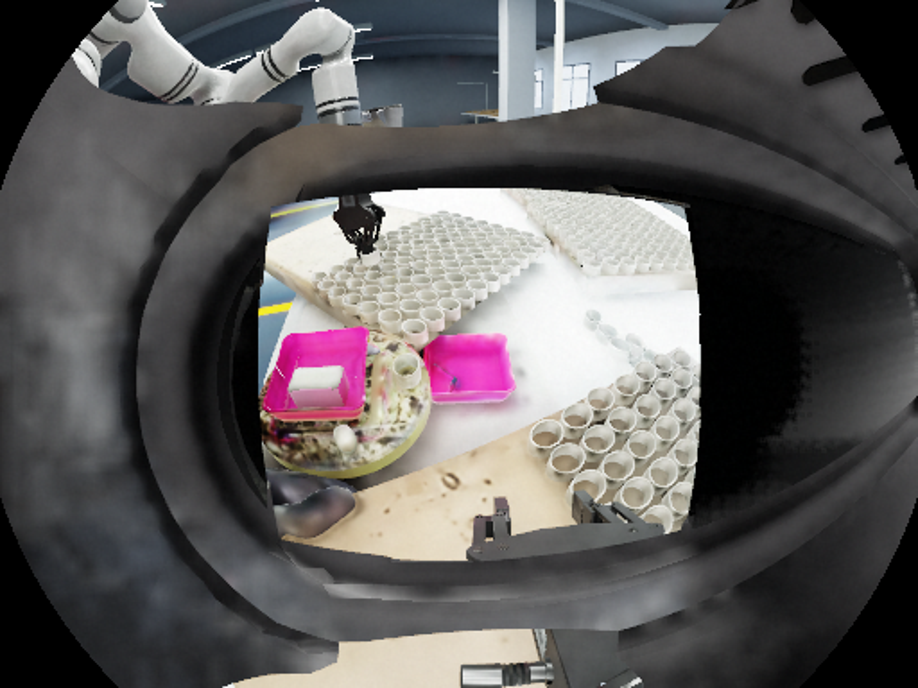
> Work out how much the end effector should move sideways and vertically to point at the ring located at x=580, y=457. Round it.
right by 5 centimetres, then up by 1 centimetre
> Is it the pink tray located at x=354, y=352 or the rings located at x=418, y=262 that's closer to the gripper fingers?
the pink tray
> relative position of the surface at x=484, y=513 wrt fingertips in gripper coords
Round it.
left by 3 centimetres, then down by 3 centimetres, then forward by 6 centimetres
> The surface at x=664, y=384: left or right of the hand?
right
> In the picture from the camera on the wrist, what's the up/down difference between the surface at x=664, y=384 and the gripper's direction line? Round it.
up by 7 centimetres
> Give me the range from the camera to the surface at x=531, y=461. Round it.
28 centimetres
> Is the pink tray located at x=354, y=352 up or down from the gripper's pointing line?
up
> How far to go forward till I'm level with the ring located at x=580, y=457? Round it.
9 centimetres
